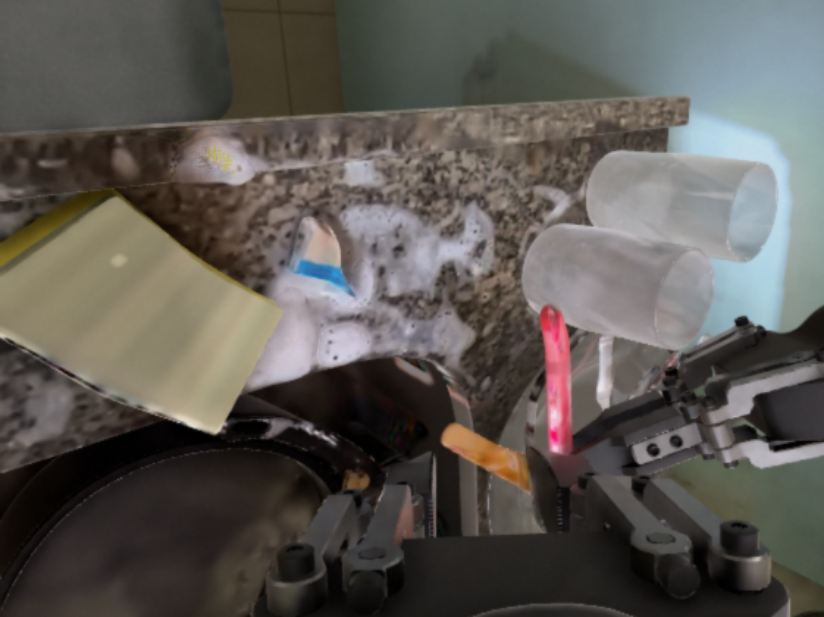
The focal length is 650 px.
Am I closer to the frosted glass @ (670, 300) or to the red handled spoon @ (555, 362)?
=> Looks like the red handled spoon.
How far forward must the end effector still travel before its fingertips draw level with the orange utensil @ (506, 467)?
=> 21.6 centimetres forward.
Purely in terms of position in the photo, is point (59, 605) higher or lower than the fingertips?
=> Point (59, 605) is lower in the photo.
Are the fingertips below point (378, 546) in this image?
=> No.
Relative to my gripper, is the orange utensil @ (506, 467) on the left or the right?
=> The answer is right.
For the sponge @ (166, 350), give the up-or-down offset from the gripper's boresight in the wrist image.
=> It's 2.9 centimetres up.
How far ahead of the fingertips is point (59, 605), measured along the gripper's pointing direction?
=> 14.4 centimetres from the fingertips.
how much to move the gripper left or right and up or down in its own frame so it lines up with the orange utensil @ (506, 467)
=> Move 3.1 centimetres to the right and 7.5 centimetres down.
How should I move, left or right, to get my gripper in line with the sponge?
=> Looks like left.
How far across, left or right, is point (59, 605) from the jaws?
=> My estimate is 23.2 centimetres to the left.
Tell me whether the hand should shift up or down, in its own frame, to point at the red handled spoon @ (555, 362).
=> Move the gripper up.
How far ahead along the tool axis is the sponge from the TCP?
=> 7.3 centimetres along the approach axis.
